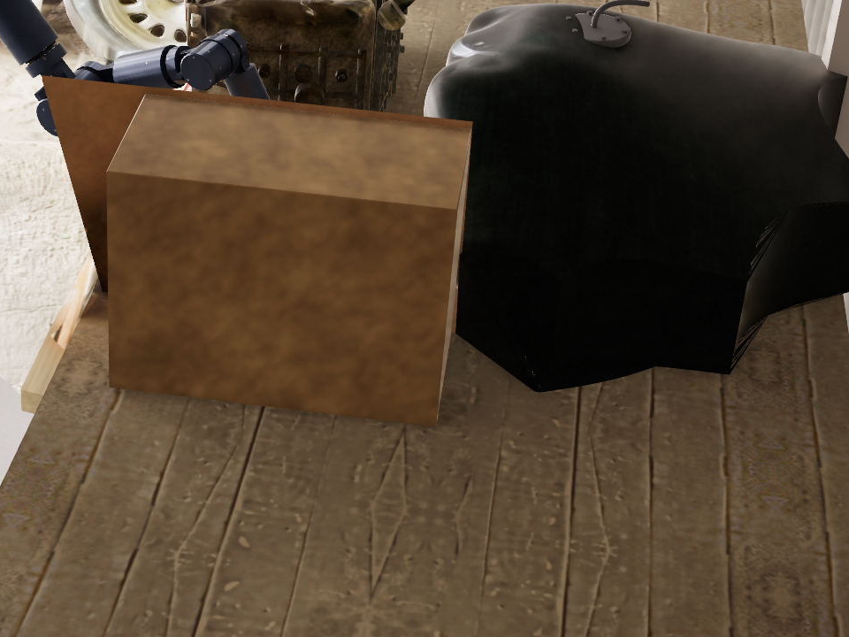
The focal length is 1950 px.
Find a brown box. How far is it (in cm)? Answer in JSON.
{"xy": [314, 274], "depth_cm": 277.0}
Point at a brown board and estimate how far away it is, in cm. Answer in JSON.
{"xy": [103, 127], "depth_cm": 298.0}
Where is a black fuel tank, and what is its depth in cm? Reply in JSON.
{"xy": [695, 138], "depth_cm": 314.4}
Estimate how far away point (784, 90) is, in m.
3.37
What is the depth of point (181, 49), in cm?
319.0
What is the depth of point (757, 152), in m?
3.17
